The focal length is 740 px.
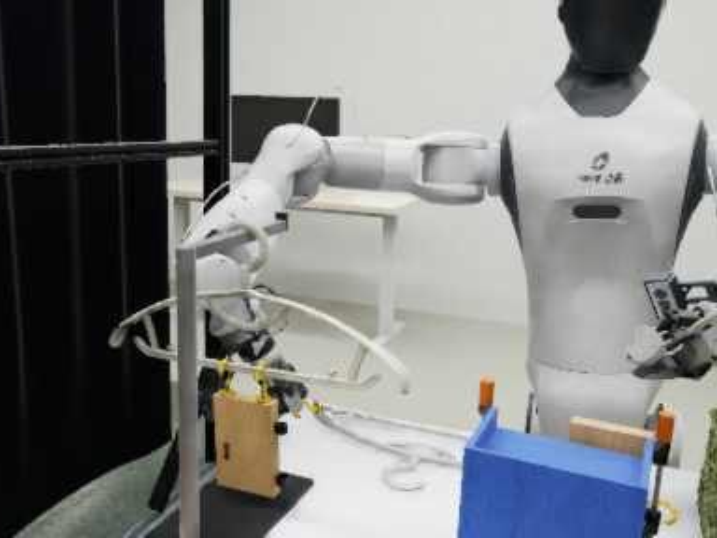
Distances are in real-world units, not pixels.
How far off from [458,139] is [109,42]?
1212mm

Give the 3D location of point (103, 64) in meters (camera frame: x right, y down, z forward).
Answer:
(-0.704, -0.565, 2.023)

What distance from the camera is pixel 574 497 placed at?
705mm

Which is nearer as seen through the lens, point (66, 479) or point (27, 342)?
point (27, 342)

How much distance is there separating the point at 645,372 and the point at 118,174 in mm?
1639

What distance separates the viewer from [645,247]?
1.16m

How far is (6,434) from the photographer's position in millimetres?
1821

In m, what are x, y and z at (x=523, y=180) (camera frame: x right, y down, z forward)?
(0.262, -0.141, 1.190)

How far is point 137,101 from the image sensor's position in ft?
7.25

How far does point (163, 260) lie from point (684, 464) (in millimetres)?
1924

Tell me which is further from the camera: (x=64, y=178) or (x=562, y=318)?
(x=64, y=178)

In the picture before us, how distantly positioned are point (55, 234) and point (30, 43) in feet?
1.56

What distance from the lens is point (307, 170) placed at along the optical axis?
1217mm

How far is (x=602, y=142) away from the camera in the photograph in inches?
44.66

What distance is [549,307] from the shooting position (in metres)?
1.24

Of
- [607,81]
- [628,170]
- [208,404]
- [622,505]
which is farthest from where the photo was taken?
[607,81]

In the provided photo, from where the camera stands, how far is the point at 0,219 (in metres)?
1.73
